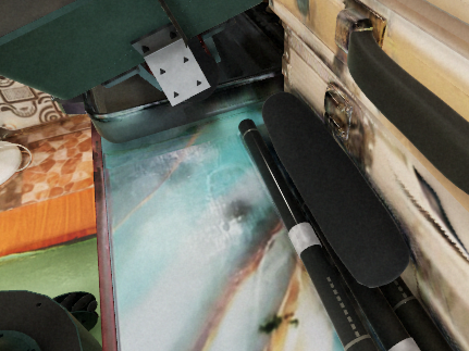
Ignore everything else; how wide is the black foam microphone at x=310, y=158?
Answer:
About 53 millimeters.
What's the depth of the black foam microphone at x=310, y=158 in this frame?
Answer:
About 318 millimeters.
